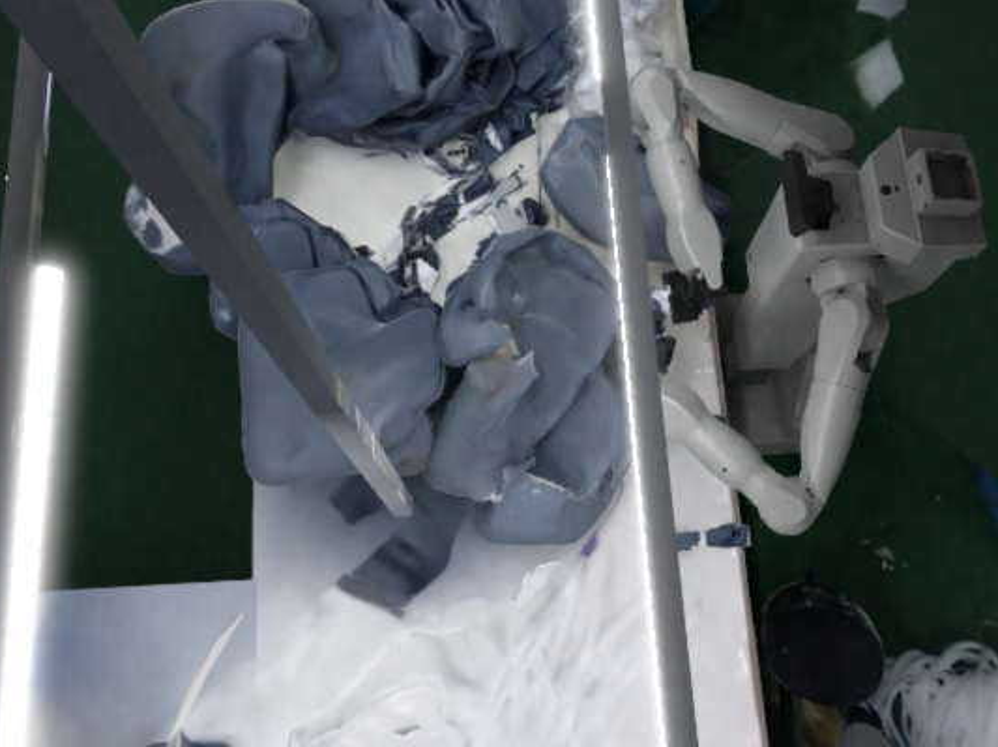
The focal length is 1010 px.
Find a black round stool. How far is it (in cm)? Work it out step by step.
Location: (839, 631)
Edge pixels: (771, 595), (872, 696)
Size in the image = √((872 - 771)² + (696 - 595)²) = 143 px
Actual size ≈ 37.2 cm
Depth = focal length · actual size / size in the image = 1010 · 37.2 / 143 = 262.7 cm
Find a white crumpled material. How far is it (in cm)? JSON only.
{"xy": [487, 703], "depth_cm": 238.3}
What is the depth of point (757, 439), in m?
3.143
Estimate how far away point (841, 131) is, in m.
2.272
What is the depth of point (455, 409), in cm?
228.2
